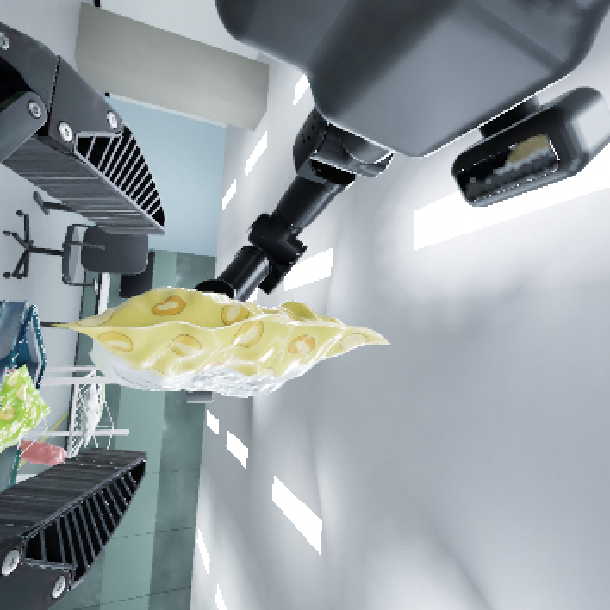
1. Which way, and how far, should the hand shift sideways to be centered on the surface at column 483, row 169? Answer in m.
0.258 m to the right to line up with the surface at column 483, row 169.
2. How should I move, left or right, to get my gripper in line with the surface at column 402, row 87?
I'd say right.
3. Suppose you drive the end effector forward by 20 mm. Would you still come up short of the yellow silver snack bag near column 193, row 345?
Yes.
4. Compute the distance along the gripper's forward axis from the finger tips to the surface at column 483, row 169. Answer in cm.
Looks like 26.6 cm.
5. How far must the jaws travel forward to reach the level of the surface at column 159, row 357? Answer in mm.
36 mm ahead.
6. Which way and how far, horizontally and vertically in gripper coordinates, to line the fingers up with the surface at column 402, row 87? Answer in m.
The sideways and vertical offset from the gripper's axis to the surface at column 402, row 87 is 0.156 m to the right and 0.264 m up.
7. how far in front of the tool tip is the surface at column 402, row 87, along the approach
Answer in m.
0.189 m forward.
